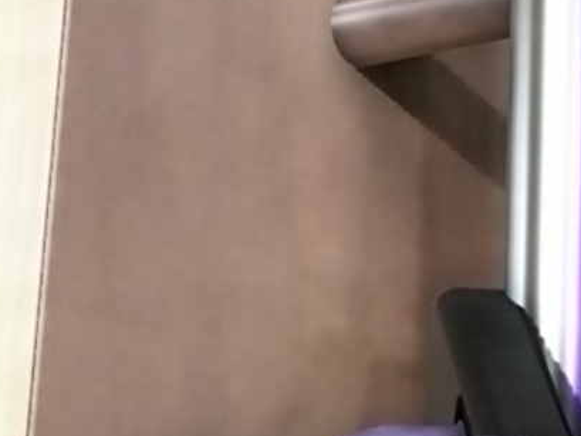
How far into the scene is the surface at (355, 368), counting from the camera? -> about 187 mm
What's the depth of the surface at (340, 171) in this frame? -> about 188 mm
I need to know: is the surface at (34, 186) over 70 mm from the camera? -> yes
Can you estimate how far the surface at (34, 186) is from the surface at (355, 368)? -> about 46 mm
